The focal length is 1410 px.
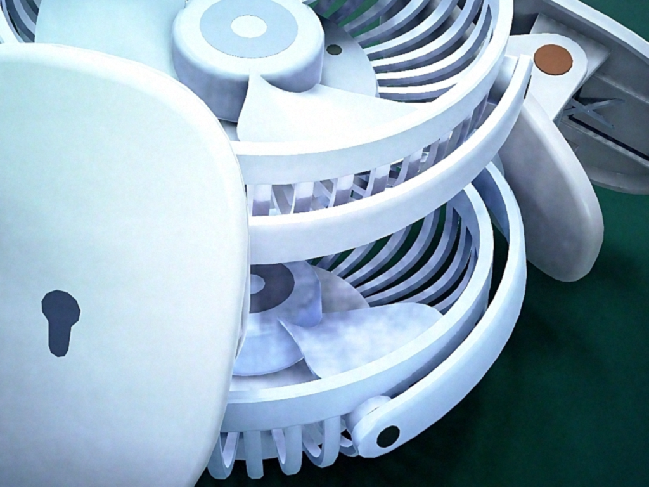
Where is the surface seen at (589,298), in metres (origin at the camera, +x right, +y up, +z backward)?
(0.086, -0.018, -0.455)

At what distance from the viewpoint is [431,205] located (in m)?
0.347

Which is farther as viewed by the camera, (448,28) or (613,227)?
(613,227)

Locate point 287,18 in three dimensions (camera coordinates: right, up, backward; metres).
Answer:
(-0.010, 0.062, -0.388)

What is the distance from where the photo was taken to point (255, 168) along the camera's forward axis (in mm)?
327

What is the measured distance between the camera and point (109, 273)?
0.288m

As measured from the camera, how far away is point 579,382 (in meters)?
0.423

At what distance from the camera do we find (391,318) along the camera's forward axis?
0.410 m

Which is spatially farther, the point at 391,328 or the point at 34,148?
the point at 391,328

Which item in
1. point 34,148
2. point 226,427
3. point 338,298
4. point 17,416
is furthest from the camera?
point 338,298

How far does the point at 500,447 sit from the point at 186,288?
149mm

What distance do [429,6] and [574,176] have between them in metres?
0.070

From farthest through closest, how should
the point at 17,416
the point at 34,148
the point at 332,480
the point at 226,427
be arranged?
the point at 332,480
the point at 226,427
the point at 17,416
the point at 34,148

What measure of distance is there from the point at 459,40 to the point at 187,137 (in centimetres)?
16.2

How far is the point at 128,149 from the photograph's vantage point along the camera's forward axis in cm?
27.5

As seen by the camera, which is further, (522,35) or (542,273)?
(542,273)

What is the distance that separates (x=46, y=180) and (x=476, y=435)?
0.173m

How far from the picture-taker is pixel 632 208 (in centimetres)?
49.5

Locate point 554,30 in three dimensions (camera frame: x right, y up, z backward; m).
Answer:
(0.069, 0.064, -0.421)

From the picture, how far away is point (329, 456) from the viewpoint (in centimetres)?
35.8

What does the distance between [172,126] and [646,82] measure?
197 mm

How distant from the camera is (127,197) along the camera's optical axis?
0.280 m

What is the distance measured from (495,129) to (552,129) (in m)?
0.051
